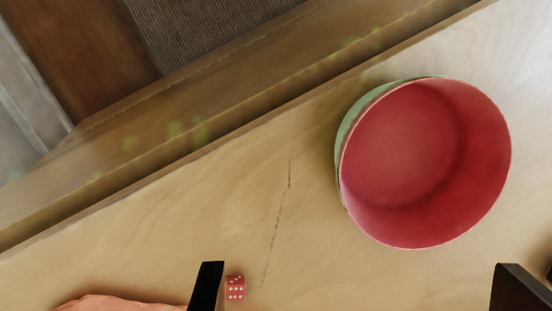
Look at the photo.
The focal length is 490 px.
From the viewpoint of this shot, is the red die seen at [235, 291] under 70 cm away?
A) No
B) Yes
B)
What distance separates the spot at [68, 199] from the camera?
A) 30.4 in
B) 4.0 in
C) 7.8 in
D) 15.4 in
D)
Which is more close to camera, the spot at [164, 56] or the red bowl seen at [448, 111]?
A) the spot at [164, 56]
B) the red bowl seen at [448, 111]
B)
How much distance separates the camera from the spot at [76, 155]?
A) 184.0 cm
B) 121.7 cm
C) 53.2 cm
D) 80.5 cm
C)
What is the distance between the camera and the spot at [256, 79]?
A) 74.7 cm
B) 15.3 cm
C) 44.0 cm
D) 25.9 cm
C)
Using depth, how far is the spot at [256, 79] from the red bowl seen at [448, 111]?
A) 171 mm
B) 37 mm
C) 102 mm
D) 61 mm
A)
